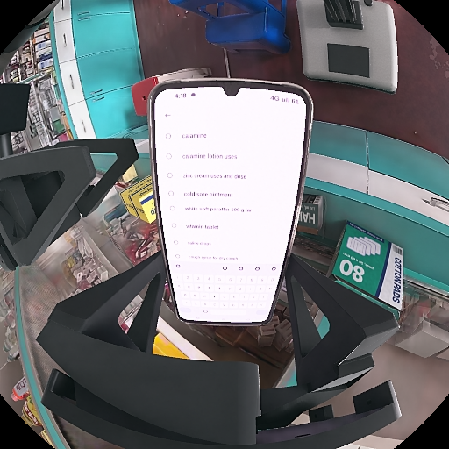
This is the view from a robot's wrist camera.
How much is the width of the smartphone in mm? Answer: 76 millimeters
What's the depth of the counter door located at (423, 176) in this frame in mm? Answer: 349 millimeters
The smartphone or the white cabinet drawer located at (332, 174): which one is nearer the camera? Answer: The smartphone
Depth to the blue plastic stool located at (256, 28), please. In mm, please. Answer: 585 millimeters
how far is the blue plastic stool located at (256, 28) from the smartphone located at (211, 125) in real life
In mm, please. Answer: 1051 millimeters
